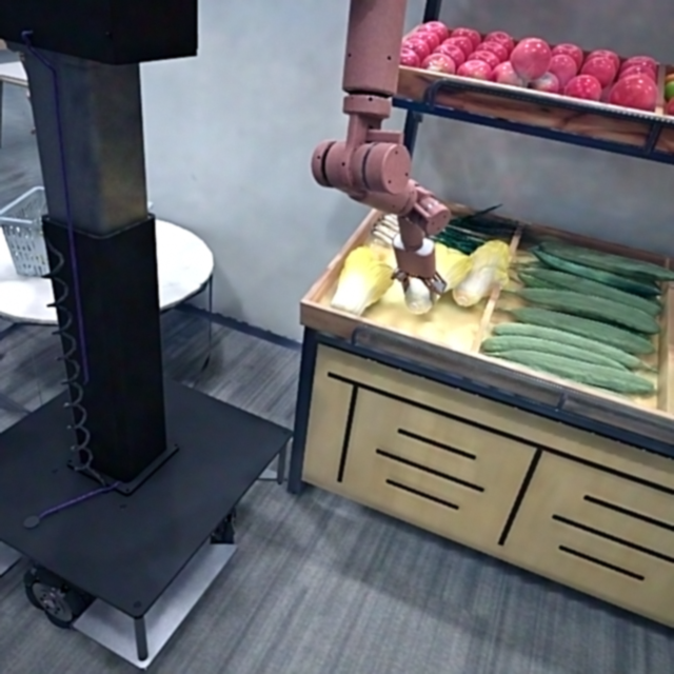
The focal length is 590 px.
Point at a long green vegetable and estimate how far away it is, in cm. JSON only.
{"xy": [539, 256], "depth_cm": 151.6}
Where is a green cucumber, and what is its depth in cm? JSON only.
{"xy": [586, 305], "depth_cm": 138.6}
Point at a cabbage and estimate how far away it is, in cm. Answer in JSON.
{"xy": [491, 255], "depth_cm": 142.3}
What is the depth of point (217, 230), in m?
2.209
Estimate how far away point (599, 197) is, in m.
1.644
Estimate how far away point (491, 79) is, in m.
1.259
